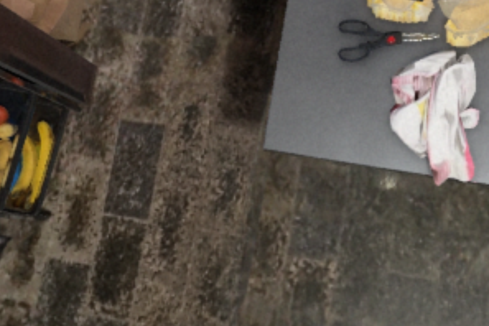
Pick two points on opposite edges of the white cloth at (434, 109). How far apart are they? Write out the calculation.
Real size ~ 26.6 cm
Endpoints: (434, 51), (434, 182)
Size in the image = 182 - 51 = 131 px
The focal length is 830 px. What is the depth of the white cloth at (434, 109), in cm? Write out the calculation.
Depth = focal length * real size / size in the image = 830 * 26.6 / 131 = 168.5 cm
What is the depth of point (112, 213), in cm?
259.7
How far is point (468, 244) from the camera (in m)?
2.44
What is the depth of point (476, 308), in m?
2.40
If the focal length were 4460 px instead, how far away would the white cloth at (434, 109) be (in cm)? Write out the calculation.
Depth = focal length * real size / size in the image = 4460 * 26.6 / 131 = 905.6 cm
